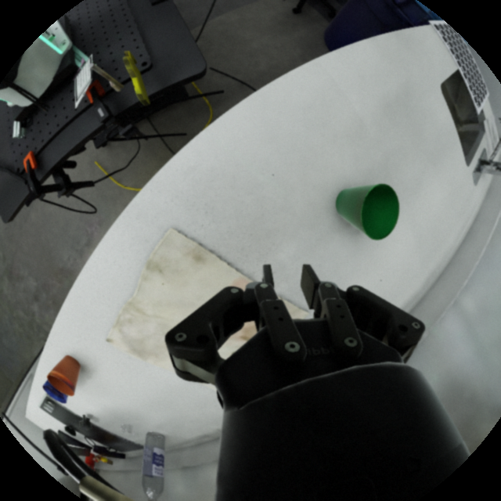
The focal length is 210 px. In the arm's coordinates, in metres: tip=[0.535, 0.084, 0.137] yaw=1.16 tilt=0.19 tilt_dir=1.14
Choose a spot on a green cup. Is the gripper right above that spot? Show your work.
Green cup: at (382, 210)
Spot straight below the gripper: (254, 232)
Error right in the picture ~ 0.192 m
Error up in the picture ~ 0.048 m
Picture right, in the arm's axes = (cos(yaw), sin(yaw)) = (cos(1.16), sin(1.16)) = (0.399, 0.917)
Picture up, in the arm's axes = (-sin(yaw), cos(yaw)) = (-0.917, 0.399)
Move = error right * picture right + error up * picture up = 0.192 * (0.399, 0.917) + 0.048 * (-0.917, 0.399) = (0.033, 0.195) m
New position = tip + move = (0.535, 0.084) + (0.033, 0.195) = (0.568, 0.279) m
Distance to move = sqrt(0.033**2 + 0.195**2) = 0.198 m
Lined up (within 0.02 m)? 0.198 >= 0.02, so no
